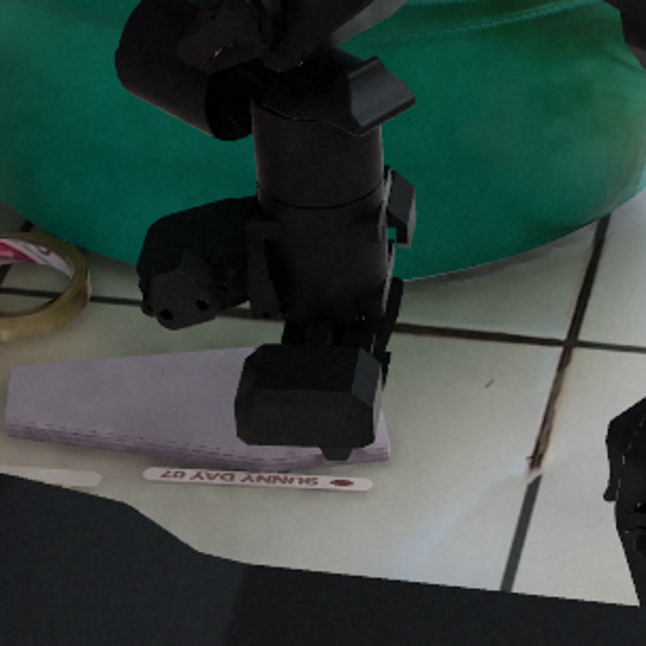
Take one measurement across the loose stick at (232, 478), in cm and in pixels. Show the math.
Real size ≈ 11.3 cm
Edge pixels: (143, 474), (372, 486)
Size in pixels = √((372 − 143)² + (486 − 474)²) = 229 px
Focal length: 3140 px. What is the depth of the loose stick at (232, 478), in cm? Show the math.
Distance from the camera = focal length × real size / size in pixels = 3140 × 11.3 / 229 = 154.9 cm
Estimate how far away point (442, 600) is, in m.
0.765
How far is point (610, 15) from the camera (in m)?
1.581
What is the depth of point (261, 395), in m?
1.376
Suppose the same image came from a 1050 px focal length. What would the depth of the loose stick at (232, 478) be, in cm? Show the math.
Distance from the camera = focal length × real size / size in pixels = 1050 × 11.3 / 229 = 51.8 cm
